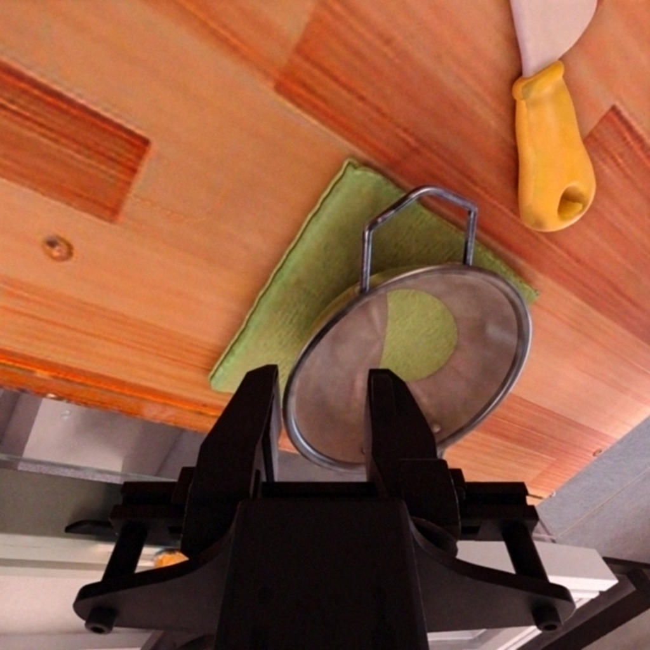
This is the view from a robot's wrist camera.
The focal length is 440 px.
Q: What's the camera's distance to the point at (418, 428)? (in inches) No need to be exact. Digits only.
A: 5
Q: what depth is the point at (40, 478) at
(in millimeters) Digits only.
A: 258
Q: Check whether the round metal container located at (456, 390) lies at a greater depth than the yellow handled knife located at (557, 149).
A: Yes.
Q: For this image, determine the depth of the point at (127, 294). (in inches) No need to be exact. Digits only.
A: 6
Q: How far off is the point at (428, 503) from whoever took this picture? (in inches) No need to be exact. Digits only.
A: 4
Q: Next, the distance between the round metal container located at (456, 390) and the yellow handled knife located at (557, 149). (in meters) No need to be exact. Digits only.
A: 0.10
